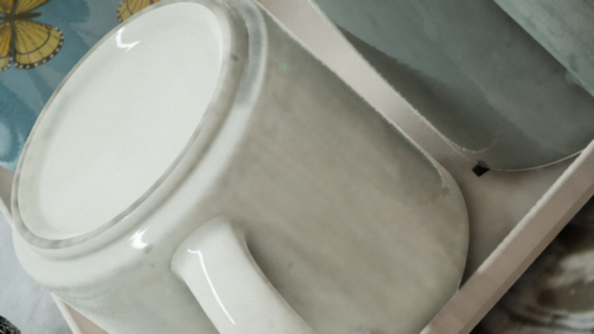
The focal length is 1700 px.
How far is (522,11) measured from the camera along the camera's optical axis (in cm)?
35.4

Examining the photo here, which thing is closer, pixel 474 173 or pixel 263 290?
pixel 263 290

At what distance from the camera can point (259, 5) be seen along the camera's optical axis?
0.393 metres

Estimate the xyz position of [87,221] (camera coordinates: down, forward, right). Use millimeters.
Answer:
(12, 385, -47)

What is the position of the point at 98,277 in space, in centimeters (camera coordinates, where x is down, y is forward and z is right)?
(2.4, 37.3, -4.4)

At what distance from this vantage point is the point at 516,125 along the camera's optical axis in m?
0.401

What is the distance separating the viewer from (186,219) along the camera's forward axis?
14.32 inches

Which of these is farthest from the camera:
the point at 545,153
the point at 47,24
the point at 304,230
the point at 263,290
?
the point at 47,24

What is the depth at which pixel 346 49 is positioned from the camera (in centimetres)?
50.0

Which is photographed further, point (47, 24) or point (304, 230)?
point (47, 24)

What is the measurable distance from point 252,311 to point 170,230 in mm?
27

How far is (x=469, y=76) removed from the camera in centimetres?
39.0

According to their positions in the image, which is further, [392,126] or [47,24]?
[47,24]

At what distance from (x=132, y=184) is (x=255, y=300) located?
0.047 meters

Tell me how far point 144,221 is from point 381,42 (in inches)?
2.76

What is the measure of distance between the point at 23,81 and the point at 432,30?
166mm

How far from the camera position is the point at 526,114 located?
1.303 feet

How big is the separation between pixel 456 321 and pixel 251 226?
0.182 feet

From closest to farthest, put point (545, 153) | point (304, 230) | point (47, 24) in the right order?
point (304, 230)
point (545, 153)
point (47, 24)

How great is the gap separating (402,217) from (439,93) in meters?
0.031

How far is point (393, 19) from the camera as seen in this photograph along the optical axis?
38.2 centimetres

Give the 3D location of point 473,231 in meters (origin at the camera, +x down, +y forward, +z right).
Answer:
(0.016, 0.417, 0.043)

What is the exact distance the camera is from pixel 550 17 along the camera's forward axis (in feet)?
1.156
